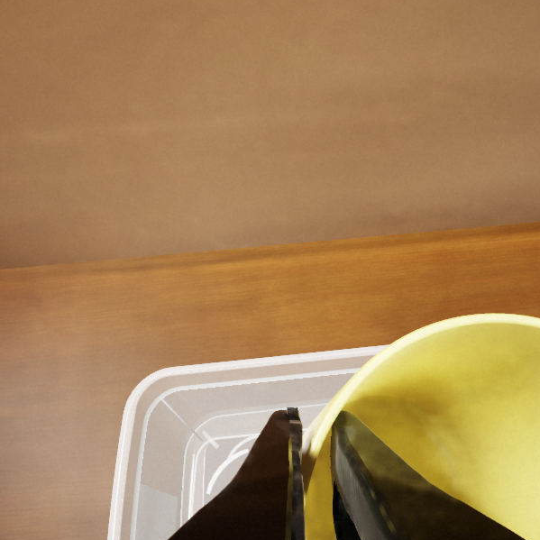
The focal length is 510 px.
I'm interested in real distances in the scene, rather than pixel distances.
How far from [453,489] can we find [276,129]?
226 mm

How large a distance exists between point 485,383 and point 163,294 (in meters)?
0.31

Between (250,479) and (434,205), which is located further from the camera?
(434,205)

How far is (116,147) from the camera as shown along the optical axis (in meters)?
0.32

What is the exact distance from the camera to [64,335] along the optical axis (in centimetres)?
38.7

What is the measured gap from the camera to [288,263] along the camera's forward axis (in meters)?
0.41

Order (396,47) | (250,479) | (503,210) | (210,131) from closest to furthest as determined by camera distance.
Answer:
(250,479) → (396,47) → (210,131) → (503,210)

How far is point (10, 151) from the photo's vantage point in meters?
0.32

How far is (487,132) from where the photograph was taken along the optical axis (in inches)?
12.92

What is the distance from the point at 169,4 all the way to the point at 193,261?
20.6 cm

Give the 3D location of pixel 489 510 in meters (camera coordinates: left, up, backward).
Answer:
(-0.063, -0.070, -0.147)

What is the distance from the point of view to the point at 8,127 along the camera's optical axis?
302 millimetres

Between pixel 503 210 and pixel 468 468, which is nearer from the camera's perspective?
pixel 468 468

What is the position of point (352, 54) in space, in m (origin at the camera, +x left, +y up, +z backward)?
(-0.044, 0.115, -0.275)

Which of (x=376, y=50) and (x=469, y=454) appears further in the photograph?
(x=376, y=50)

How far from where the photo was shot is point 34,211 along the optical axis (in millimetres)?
365

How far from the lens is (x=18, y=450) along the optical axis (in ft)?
1.13

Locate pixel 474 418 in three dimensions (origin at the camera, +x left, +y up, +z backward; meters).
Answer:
(-0.058, -0.042, -0.144)

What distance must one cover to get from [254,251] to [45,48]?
0.681 feet

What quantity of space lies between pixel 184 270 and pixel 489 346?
0.33 m

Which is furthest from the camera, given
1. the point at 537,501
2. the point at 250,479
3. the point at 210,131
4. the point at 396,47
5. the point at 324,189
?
the point at 324,189

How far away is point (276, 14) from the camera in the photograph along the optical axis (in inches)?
10.01

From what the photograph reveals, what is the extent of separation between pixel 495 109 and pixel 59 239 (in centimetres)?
31.7
